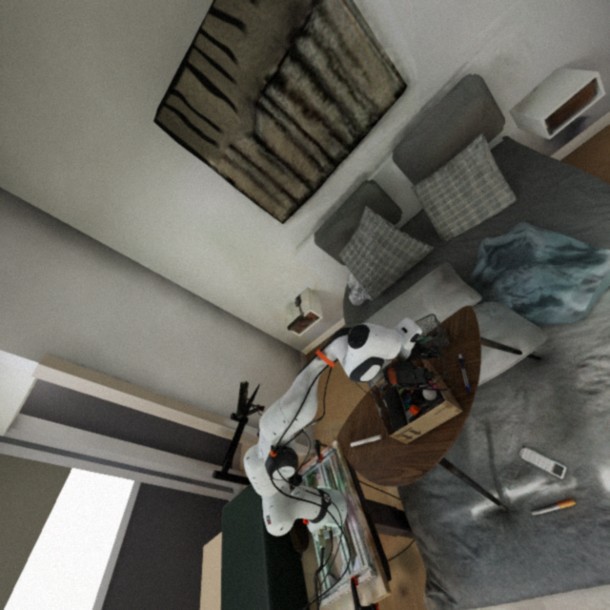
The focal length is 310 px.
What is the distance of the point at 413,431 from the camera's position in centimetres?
100.6

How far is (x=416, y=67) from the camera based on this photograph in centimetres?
186.6

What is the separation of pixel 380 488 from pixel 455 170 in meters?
2.113

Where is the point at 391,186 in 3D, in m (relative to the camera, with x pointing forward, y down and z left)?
(2.259, -0.879, -0.639)

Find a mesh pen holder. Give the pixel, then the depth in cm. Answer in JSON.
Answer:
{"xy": [443, 331], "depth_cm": 109.8}

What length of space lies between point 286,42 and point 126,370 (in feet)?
7.212

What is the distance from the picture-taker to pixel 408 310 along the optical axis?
5.398 ft

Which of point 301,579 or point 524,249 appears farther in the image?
point 524,249

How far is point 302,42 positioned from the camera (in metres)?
1.747

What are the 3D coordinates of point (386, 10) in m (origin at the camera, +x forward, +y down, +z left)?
(1.691, -1.635, -0.452)

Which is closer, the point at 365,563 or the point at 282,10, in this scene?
the point at 365,563

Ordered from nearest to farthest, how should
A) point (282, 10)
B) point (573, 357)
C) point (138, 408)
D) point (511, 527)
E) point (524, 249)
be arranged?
point (511, 527), point (573, 357), point (524, 249), point (282, 10), point (138, 408)

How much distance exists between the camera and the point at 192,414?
6.835 ft

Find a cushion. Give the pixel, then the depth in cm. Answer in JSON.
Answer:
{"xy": [371, 259], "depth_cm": 204.7}

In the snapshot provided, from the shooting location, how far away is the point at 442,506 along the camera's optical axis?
1303mm

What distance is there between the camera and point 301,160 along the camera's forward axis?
2.153m

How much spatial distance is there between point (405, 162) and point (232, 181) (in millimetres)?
1208

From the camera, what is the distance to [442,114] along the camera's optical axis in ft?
6.027

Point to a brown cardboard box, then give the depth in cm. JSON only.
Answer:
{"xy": [407, 432], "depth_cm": 100.5}

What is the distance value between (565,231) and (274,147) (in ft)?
5.703

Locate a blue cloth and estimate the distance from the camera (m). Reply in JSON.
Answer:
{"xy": [570, 275], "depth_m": 1.294}
